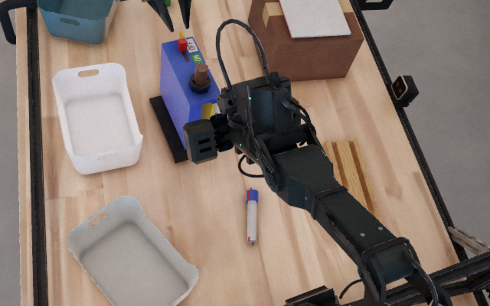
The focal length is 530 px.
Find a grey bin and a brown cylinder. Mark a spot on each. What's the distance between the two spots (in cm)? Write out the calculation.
Grey bin: pixel (112, 243), depth ≈ 91.0 cm
Brown cylinder: pixel (203, 76), depth ≈ 85.7 cm
Offset across the image ≈ 32.1 cm
Depth offset = 91.0 − 85.7 = 5.3 cm
Total distance = √(offset across the image² + depth offset²) = √(32.1² + 5.3²) = 32.5 cm
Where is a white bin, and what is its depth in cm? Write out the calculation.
Pixel: (96, 105)
Edge pixels: (88, 65), (109, 169)
Apparent span = √((109 − 88)² + (169 − 65)²) = 106 px
Physical span ≈ 20.1 cm
Distance = focal length × physical span / apparent span = 530 × 20.1 / 106 = 100.5 cm
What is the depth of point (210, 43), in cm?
117.7
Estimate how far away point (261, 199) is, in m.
1.00
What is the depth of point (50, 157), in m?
0.98
